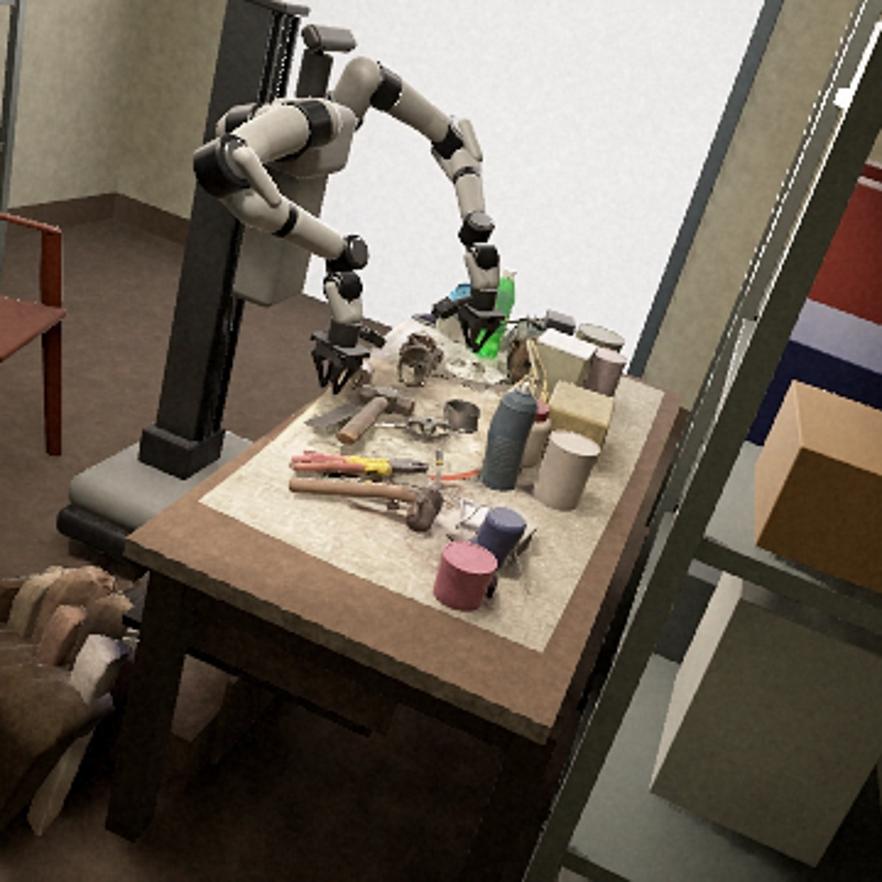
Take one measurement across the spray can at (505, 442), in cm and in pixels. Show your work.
True size ≈ 20.1 cm
Edges: (492, 489), (523, 385)
Size in the image = sqrt((523 - 492)^2 + (489 - 385)^2) = 109 px
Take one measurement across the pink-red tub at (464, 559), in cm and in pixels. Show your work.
True size ≈ 10.0 cm
Edges: (450, 607), (475, 544)
Size in the image = sqrt((475 - 450)^2 + (607 - 544)^2) = 68 px
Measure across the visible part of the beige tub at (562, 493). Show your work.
True size ≈ 14.6 cm
Edges: (549, 506), (578, 433)
Size in the image = sqrt((578 - 549)^2 + (506 - 433)^2) = 79 px
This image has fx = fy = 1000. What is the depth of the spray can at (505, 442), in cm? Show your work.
Distance = focal length * true size / size in the image = 1000 * 20.1 / 109 = 184.4 cm
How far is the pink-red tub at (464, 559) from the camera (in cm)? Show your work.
Distance = focal length * true size / size in the image = 1000 * 10.0 / 68 = 147.1 cm
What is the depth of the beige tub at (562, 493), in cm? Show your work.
Distance = focal length * true size / size in the image = 1000 * 14.6 / 79 = 184.8 cm
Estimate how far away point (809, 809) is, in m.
1.189
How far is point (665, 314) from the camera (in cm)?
380.9
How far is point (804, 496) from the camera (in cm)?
94.3
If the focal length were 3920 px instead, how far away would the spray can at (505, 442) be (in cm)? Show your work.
Distance = focal length * true size / size in the image = 3920 * 20.1 / 109 = 722.9 cm
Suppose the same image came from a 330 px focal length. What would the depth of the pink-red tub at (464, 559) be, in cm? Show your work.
Distance = focal length * true size / size in the image = 330 * 10.0 / 68 = 48.5 cm
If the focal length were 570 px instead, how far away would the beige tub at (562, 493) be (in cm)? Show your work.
Distance = focal length * true size / size in the image = 570 * 14.6 / 79 = 105.3 cm
